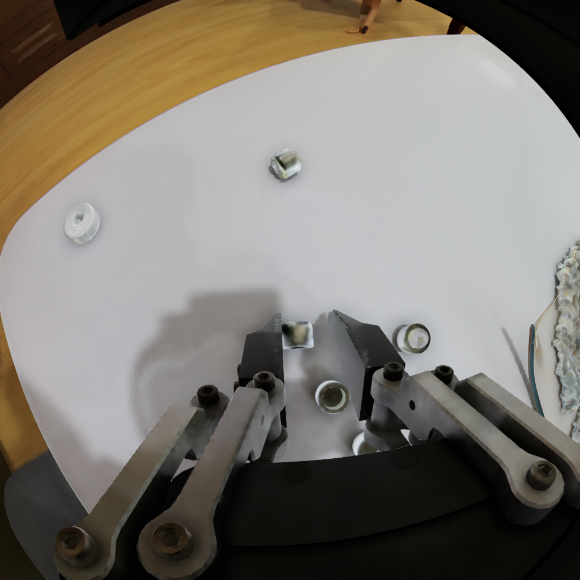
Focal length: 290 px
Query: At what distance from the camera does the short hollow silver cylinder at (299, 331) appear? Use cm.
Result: Estimated at 12.8 cm.
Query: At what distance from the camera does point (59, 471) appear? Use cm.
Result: Estimated at 28.6 cm.
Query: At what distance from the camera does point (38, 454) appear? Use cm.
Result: Estimated at 31.9 cm.
